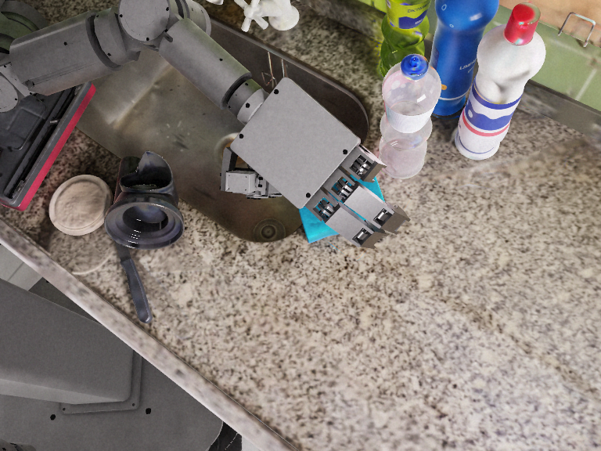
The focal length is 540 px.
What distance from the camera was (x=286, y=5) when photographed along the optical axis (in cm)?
83.0

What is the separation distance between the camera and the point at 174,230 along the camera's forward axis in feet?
2.382

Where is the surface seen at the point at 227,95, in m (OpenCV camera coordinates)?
(-0.078, -0.137, 0.572)

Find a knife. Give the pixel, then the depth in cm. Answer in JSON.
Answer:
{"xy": [127, 265], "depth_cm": 72.7}

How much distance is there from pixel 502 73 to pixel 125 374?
0.983 m

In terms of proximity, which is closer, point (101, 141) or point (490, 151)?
point (490, 151)

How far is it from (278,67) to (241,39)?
81 mm

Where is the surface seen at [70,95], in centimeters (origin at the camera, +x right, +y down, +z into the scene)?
(-35.5, -20.1, 83.3)

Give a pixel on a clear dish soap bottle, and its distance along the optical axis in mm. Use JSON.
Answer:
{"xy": [404, 156], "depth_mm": 690}

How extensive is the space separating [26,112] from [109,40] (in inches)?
11.19

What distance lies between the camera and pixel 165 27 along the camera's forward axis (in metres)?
0.571

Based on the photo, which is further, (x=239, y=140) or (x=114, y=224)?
(x=114, y=224)

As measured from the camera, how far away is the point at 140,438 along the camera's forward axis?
1.170 meters

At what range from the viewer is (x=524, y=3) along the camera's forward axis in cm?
53.1

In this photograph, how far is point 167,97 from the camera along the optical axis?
1.023 meters

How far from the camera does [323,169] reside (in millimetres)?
555

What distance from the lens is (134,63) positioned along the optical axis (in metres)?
0.976

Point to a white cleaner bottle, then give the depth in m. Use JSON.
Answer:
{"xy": [488, 93], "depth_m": 0.613}

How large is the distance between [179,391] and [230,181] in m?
0.779

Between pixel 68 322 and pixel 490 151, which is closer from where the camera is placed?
pixel 490 151
